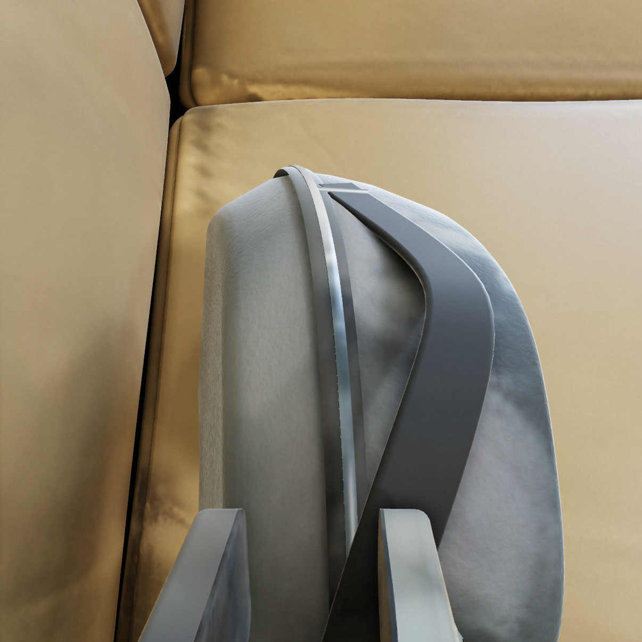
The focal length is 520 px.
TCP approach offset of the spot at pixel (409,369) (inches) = 2
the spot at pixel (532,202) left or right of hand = right
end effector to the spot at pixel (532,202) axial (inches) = 11
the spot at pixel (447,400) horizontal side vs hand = right
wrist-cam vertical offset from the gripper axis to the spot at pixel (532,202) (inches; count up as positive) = 2
